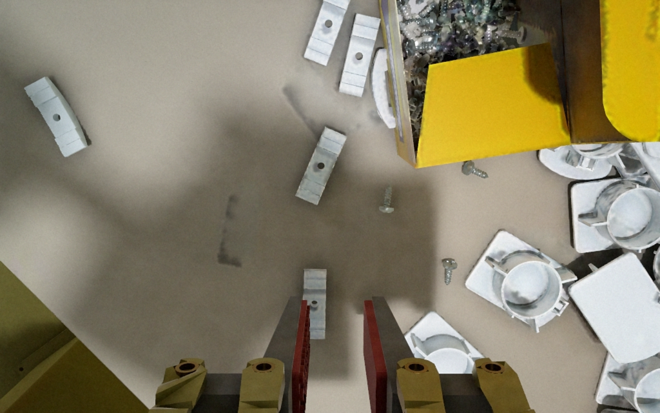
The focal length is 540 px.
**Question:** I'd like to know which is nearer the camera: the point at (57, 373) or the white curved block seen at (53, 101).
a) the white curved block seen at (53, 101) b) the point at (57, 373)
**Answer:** a) the white curved block seen at (53, 101)

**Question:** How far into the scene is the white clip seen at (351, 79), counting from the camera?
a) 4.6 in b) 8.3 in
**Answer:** b) 8.3 in

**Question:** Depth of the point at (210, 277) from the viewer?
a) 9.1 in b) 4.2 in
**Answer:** a) 9.1 in

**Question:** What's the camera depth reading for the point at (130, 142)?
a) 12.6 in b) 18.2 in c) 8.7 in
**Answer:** c) 8.7 in

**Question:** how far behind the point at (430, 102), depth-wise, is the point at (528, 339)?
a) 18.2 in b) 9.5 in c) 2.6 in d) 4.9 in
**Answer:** c) 2.6 in

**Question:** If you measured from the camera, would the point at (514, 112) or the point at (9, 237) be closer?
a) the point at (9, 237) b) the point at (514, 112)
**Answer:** b) the point at (514, 112)

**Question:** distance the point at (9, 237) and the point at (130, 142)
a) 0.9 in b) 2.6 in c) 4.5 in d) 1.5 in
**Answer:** b) 2.6 in

